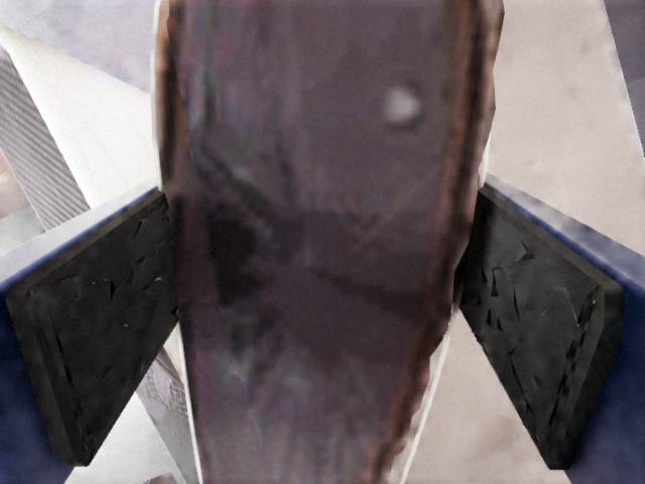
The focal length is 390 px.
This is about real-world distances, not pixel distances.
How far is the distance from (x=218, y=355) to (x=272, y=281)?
0.065 feet

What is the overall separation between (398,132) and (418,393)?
1.85 inches

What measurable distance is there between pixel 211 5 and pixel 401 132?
0.036 meters

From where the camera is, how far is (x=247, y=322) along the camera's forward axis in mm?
76

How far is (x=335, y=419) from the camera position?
0.078 meters

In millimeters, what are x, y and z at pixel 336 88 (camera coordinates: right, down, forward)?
(2, -23, 60)

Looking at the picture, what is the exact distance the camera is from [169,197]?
72mm

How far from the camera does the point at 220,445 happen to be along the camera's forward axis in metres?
0.082

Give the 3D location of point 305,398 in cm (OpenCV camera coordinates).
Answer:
(-0.3, 3.1, 7.7)

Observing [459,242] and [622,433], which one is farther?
[459,242]

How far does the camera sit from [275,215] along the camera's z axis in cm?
6.9

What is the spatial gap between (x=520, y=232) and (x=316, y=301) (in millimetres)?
35

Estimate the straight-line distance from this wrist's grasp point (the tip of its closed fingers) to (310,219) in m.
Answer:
0.023

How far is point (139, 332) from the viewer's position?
0.061 meters

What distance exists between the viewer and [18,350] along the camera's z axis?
1.60 inches

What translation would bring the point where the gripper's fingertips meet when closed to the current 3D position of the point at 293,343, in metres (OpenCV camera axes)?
(-0.005, 0.022, -0.015)

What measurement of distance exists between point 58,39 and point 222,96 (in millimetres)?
115

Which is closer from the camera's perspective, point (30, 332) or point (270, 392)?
point (30, 332)

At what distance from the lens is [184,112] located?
0.069 meters

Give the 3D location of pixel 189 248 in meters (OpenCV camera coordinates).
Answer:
(-0.025, 0.001, 0.074)

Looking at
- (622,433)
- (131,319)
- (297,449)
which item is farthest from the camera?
(297,449)

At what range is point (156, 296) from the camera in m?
0.068

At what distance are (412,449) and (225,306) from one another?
4.9 centimetres

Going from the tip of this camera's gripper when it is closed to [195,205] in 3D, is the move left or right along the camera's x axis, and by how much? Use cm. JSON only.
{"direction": "left", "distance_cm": 2.3}

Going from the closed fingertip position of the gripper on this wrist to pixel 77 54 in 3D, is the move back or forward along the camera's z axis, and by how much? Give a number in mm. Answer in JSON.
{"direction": "forward", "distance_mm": 50}

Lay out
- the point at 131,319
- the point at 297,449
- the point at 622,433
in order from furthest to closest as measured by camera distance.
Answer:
the point at 297,449 → the point at 131,319 → the point at 622,433

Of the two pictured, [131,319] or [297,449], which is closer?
[131,319]
